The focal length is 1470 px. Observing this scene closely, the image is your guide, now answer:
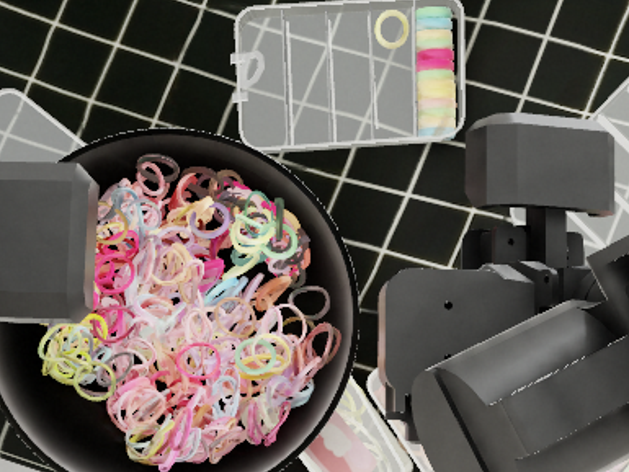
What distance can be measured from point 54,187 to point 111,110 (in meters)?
0.23

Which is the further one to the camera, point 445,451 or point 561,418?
point 445,451

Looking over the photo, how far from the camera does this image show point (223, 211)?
2.386 ft

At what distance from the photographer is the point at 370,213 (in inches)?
30.54

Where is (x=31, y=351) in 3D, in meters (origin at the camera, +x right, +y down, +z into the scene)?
(-0.142, 0.058, 0.730)

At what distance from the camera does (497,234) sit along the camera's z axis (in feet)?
2.00

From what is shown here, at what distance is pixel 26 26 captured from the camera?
791mm

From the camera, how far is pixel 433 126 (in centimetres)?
76.6

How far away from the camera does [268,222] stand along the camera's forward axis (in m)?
0.73

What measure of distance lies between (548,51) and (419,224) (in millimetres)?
115

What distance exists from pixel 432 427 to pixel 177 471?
0.26 m

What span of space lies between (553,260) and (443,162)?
178 mm

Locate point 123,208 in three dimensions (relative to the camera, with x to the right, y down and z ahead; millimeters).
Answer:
(-98, -14, 749)

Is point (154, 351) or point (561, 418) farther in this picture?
point (154, 351)

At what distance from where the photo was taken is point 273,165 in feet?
2.32

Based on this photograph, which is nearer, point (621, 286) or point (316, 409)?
point (621, 286)

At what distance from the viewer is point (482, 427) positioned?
0.47 meters
